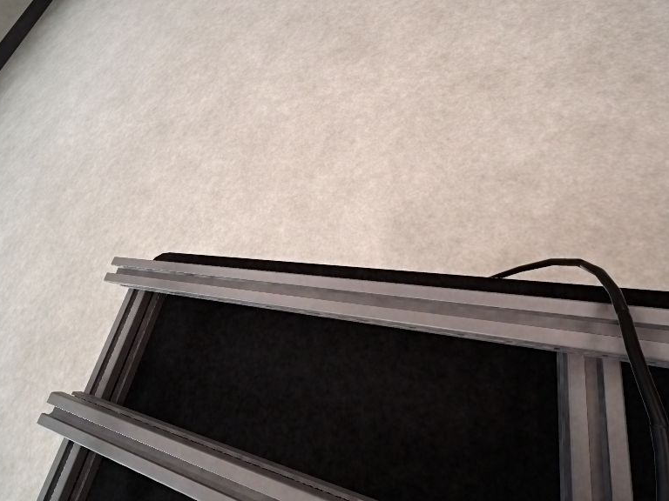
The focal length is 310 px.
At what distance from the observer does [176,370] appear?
232 millimetres

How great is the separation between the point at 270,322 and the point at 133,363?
0.114 metres

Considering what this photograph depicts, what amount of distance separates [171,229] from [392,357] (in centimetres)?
133.4

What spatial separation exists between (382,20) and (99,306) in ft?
5.393

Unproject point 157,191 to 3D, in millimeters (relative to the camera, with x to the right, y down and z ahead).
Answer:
(-783, -263, 1445)

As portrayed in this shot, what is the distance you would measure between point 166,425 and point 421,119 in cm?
108.5

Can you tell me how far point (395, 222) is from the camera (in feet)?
3.058

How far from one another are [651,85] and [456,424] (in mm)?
1145

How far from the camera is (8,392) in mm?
1301

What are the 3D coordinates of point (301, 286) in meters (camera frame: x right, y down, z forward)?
(-0.018, 0.020, 0.179)

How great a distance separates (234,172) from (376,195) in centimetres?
63.2

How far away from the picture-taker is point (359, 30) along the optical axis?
53.05 inches

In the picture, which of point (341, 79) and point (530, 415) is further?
point (341, 79)

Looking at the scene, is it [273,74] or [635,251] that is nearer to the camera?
[635,251]

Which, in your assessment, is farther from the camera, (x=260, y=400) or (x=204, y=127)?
(x=204, y=127)

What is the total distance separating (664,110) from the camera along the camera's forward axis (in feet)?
2.488

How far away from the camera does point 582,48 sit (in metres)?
0.912

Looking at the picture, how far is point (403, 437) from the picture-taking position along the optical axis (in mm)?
161

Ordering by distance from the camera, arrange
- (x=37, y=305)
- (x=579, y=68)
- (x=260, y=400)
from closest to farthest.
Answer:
1. (x=260, y=400)
2. (x=579, y=68)
3. (x=37, y=305)

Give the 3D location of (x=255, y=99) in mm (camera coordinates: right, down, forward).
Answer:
(-349, -682, 1436)

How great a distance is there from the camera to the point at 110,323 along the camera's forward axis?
123.2 cm

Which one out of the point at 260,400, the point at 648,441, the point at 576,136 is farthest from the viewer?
the point at 576,136

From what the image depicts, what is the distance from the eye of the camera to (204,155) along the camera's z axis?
4.657 feet
